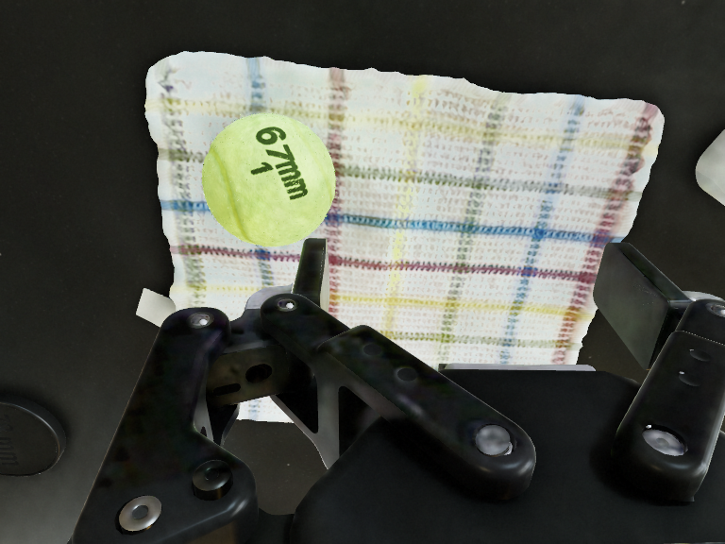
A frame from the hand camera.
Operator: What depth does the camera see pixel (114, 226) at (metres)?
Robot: 0.302 m
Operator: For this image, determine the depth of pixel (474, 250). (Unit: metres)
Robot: 0.313 m
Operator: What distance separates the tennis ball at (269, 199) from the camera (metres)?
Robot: 0.225 m
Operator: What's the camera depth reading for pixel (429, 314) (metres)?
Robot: 0.335 m
